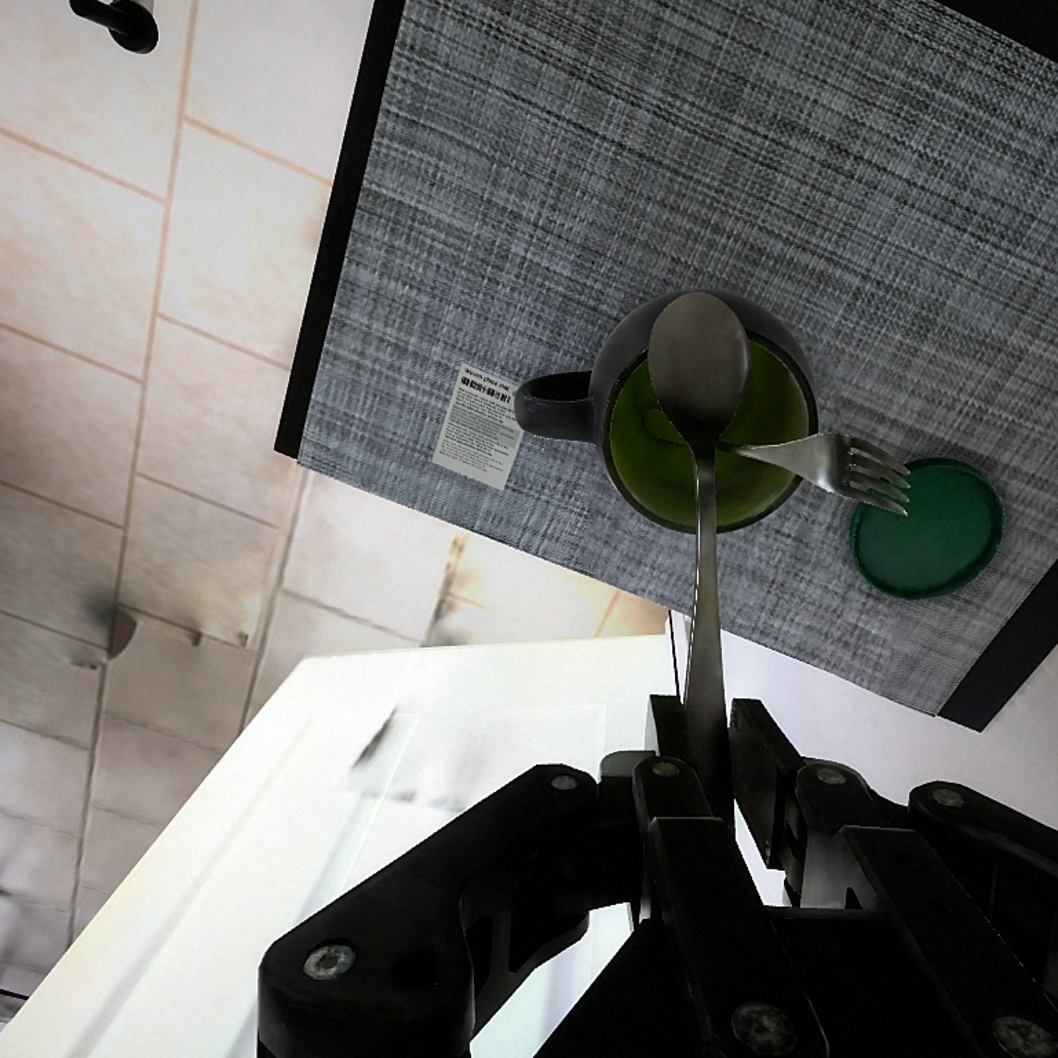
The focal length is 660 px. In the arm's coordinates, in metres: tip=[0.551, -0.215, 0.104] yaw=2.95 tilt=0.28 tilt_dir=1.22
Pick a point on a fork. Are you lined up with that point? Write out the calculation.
Fork: at (832, 455)
Where the gripper would land: (672, 526)
Gap right in the picture ~ 0.057 m
Gap up in the picture ~ 0.041 m
Picture right, in the arm's axes = (cos(yaw), sin(yaw)) = (cos(2.95), sin(2.95)) = (-0.982, 0.190)
Picture up, in the arm's axes = (-sin(yaw), cos(yaw)) = (-0.190, -0.982)
Move = gap right * picture right + gap up * picture up = 0.057 * (-0.982, 0.190) + 0.041 * (-0.190, -0.982) = (-0.064, -0.029) m
New position = tip + move = (0.551, -0.215) + (-0.064, -0.029) = (0.487, -0.244) m
Distance to move = sqrt((-0.064)**2 + (-0.029)**2) = 0.070 m
Lined up (within 0.02 m)? 0.070 >= 0.02, so no
